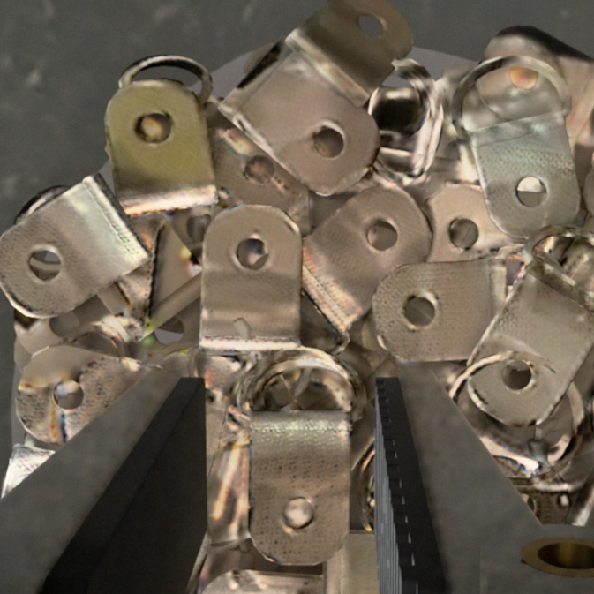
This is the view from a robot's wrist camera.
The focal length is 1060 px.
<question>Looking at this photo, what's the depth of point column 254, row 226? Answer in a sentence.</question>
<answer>From the viewpoint of this photo, point column 254, row 226 is 5.9 in away.</answer>
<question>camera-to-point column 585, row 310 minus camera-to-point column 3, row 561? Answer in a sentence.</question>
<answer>Depth-wise, point column 585, row 310 exceeds point column 3, row 561 by 3.0 in.</answer>
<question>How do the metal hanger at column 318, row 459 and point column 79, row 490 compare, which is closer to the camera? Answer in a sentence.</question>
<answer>Measured from the camera, the closer of the metal hanger at column 318, row 459 and point column 79, row 490 is point column 79, row 490.</answer>
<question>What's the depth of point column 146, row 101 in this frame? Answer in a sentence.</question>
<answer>In camera coordinates, point column 146, row 101 has a depth of 5.9 in.</answer>
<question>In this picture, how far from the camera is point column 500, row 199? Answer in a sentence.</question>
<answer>The depth of point column 500, row 199 is 6.0 in.</answer>
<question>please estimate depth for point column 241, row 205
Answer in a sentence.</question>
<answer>The camera sees point column 241, row 205 at a depth of 5.9 in.</answer>
